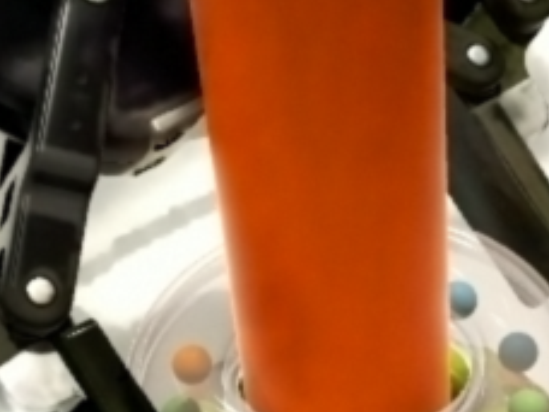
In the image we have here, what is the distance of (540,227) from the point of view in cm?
40.0

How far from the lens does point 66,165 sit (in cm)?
36.1

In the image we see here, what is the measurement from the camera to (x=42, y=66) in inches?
14.73

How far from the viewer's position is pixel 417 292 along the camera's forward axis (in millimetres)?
357

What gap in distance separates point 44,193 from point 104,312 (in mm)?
150

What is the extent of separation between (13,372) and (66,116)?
4.5 centimetres

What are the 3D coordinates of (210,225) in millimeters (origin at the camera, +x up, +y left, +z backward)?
(-5, 16, -533)

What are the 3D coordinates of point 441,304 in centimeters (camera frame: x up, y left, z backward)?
(-1.7, -2.9, -36.8)

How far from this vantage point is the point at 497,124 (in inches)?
15.86

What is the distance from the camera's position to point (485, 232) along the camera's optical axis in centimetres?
41.5

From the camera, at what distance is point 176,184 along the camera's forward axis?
54.6cm

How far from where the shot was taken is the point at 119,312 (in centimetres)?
51.0

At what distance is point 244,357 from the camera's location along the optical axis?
376 mm

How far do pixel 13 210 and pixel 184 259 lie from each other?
0.162 metres

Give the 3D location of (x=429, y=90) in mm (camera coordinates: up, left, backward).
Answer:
(18, -24, -334)
